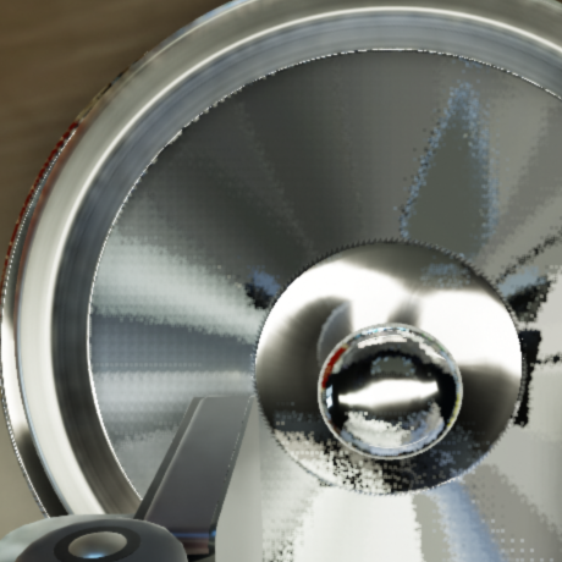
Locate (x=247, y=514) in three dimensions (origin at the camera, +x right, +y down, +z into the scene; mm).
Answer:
(-3, 24, 94)

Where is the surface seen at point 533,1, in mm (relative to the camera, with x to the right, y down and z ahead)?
(29, -32, 108)

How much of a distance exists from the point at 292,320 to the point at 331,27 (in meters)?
0.04

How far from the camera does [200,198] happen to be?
4.71 inches

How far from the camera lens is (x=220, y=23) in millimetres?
112

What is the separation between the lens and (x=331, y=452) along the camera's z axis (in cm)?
12.4

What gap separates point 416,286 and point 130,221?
0.122 feet

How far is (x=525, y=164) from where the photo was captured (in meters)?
0.12

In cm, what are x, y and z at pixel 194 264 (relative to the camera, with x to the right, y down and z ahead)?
(-1.1, -0.2, 12.1)

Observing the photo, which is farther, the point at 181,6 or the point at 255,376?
the point at 181,6

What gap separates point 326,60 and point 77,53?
49 millimetres

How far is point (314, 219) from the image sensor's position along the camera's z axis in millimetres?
117

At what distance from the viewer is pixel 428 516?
12.6 centimetres

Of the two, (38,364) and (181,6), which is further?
(181,6)

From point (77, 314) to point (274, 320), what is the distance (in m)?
0.03

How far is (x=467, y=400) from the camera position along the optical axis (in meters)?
0.12

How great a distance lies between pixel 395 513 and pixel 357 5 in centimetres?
6.6

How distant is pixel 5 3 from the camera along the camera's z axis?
146 mm

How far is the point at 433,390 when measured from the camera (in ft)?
0.36

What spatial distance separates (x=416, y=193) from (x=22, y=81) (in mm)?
68
